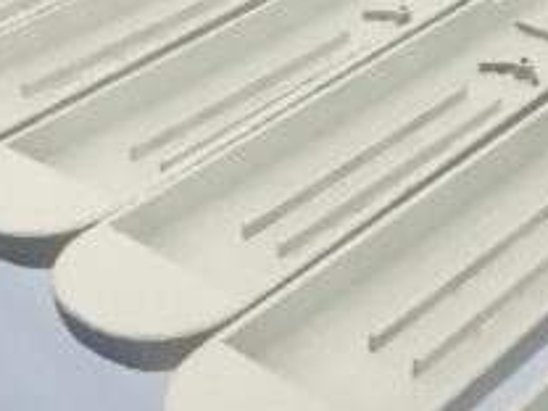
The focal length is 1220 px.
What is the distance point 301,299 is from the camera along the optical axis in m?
0.162

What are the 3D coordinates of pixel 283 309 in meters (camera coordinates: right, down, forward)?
(0.001, 0.014, 0.160)

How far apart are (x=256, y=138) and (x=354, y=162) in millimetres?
18

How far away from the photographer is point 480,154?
188 mm

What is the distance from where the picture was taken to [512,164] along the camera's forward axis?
196mm

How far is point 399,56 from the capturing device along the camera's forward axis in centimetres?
21.7

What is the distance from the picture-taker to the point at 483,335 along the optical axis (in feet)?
0.548

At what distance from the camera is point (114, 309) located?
0.156 m

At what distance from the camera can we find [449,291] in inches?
6.84

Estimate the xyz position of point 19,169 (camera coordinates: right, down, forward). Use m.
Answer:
(-0.039, -0.005, 0.183)

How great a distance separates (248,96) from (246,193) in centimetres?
3.3

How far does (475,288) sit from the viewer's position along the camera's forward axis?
17.6 cm

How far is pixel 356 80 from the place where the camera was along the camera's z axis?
0.686 ft

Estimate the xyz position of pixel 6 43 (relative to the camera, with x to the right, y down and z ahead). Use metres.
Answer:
(-0.050, -0.030, 0.224)

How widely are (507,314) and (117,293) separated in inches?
2.12
